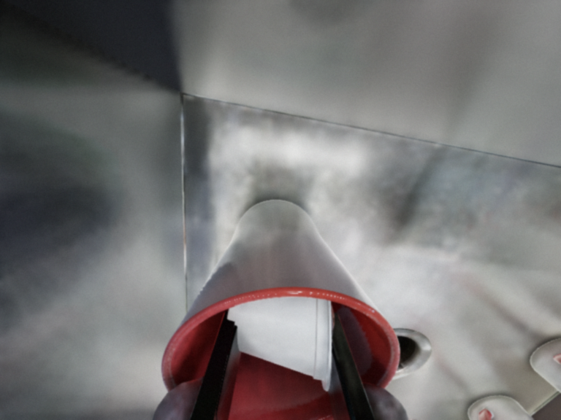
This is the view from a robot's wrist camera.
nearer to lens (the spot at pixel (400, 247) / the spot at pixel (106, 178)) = spot at pixel (106, 178)
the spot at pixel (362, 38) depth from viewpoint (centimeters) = 3.4
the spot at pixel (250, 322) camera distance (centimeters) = 7.4
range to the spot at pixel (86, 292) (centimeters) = 7.7
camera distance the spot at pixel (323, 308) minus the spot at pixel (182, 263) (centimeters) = -9.9
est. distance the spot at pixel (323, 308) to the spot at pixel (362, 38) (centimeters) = 8.3
